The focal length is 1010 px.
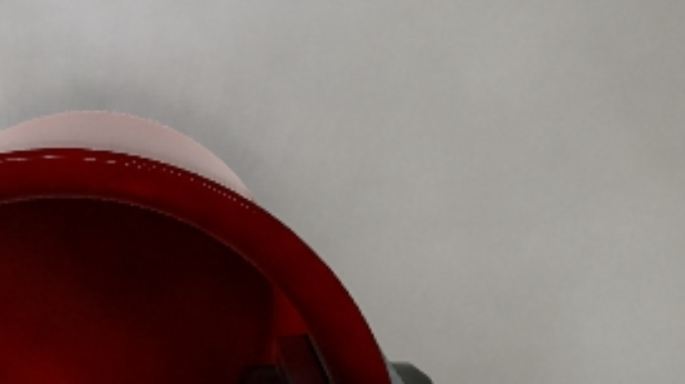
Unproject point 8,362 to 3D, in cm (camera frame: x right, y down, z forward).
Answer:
(-7.1, 3.7, 20.9)

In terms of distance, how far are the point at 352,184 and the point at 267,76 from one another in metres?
0.032

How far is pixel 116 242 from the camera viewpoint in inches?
8.18

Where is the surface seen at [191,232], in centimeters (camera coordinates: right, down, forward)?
(-3.2, 0.8, 21.1)

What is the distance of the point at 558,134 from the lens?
24.4cm

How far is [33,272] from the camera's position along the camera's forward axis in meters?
0.206

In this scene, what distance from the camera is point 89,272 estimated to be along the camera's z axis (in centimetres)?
20.8

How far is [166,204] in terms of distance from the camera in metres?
0.129

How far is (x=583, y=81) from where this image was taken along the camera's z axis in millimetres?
242

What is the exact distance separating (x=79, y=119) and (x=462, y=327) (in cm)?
11.0

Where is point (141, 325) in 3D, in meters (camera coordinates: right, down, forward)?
(-0.043, 0.029, 0.213)

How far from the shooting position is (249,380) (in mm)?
153

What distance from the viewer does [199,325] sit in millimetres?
215

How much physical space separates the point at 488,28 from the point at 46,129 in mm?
106

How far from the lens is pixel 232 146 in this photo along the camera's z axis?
0.751 ft
